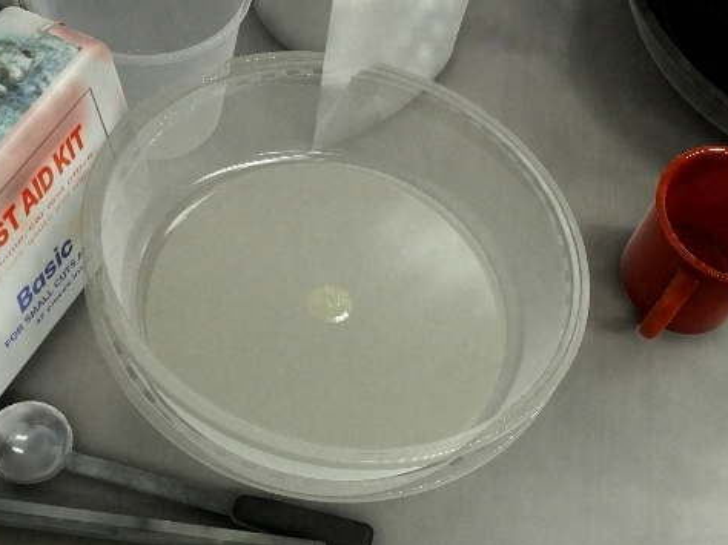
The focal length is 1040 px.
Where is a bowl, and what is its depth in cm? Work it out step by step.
Pixel: (318, 352)
Edges: (159, 87), (506, 434)
Size in the image = √((506 - 159)² + (434 - 87)²) = 491 px
True size ≈ 25.8 cm
Depth = focal length · true size / size in the image = 1040 · 25.8 / 491 = 54.6 cm
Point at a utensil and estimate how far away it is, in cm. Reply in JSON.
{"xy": [23, 438], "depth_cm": 53.6}
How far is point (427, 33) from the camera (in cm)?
60.9
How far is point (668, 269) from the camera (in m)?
0.59
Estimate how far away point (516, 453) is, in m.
0.59
